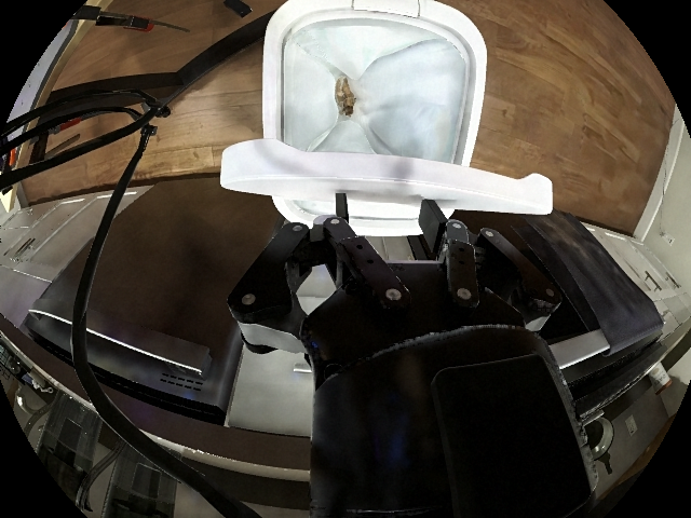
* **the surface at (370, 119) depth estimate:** 537 millimetres
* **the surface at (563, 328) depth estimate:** 325 millimetres
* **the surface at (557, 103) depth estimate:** 665 millimetres
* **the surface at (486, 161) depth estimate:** 875 millimetres
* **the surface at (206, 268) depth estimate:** 438 millimetres
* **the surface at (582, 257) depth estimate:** 370 millimetres
